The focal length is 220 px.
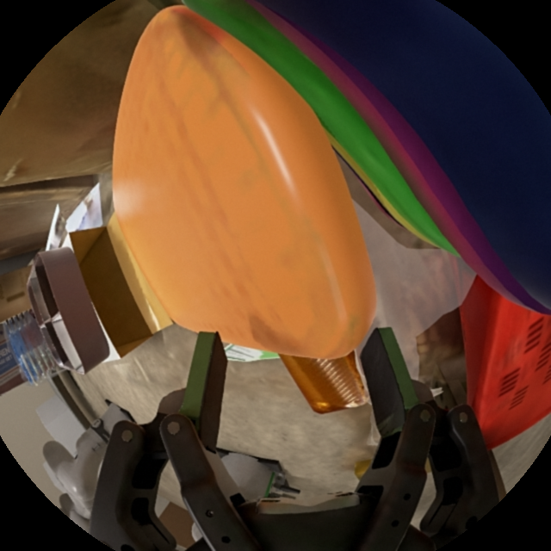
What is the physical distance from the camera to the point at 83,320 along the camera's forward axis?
0.231 metres

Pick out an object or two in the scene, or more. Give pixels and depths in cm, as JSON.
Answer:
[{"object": "orange slab", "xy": [219, 247], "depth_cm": 9.2}, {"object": "brown lunch box tray", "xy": [83, 325], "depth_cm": 23.1}]

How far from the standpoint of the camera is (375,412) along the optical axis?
76 mm

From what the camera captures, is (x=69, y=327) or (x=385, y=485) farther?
(x=69, y=327)

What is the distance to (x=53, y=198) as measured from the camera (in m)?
0.246

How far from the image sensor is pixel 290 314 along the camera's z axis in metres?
0.084

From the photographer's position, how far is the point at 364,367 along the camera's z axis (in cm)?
9.4

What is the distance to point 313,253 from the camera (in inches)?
2.49

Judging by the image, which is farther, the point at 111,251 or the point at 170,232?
the point at 111,251

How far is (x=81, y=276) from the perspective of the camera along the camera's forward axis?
244 mm

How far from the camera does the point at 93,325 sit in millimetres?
247

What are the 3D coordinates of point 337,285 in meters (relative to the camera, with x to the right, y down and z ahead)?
(0.019, 0.003, 0.065)

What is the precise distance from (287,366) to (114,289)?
36.3cm

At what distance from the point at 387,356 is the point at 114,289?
45.3cm

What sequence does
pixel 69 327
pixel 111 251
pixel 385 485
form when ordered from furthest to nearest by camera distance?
pixel 111 251 → pixel 69 327 → pixel 385 485

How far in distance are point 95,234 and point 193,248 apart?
1.205 feet

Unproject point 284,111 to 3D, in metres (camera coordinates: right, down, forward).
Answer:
(0.002, -0.045, 0.049)

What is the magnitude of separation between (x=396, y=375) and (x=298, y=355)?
0.047 meters
